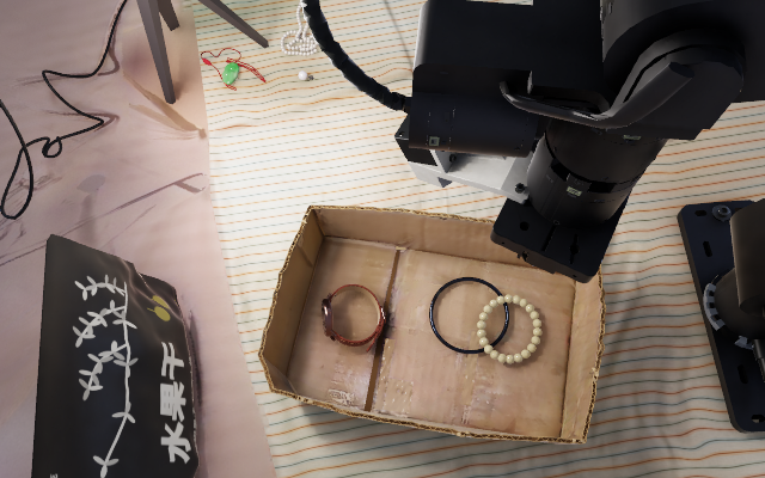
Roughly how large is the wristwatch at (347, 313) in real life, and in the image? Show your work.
Actual span ≈ 5.7 cm
Edge pixels: (321, 304), (383, 325)
Apparent span = sqrt((383 - 321)^2 + (325 - 304)^2) = 65 px
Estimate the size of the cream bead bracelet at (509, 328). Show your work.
Actual span ≈ 5.8 cm
Edge pixels: (509, 295), (509, 362)
Apparent span = 362 - 295 = 67 px
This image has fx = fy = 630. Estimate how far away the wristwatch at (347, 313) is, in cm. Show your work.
Distance from the camera = focal length * actual span / apparent span = 630 * 5.7 / 65 = 55.2 cm
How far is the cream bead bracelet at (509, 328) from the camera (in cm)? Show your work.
Distance from the camera = focal length * actual span / apparent span = 630 * 5.8 / 67 = 54.5 cm
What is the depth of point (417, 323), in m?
0.555
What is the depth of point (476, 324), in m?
0.551
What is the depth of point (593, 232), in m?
0.365
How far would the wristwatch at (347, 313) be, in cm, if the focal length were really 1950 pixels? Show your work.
Distance from the camera = focal length * actual span / apparent span = 1950 * 5.7 / 65 = 171.0 cm
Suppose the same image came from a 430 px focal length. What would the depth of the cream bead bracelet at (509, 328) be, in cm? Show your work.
Distance from the camera = focal length * actual span / apparent span = 430 * 5.8 / 67 = 37.2 cm
